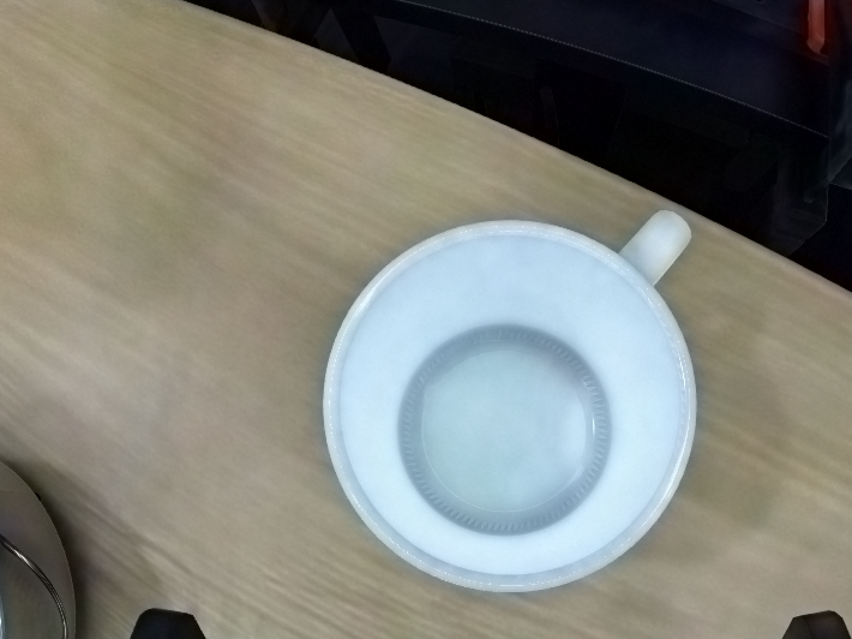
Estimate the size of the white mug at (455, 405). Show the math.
Physical size ≈ 7.8 cm
Edge pixels: (322, 410), (695, 397)
Size in the image = √((695 - 322)² + (410 - 397)²) = 373 px
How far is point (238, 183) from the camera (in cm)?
24.7
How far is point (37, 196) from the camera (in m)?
0.246
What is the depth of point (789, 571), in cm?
20.5
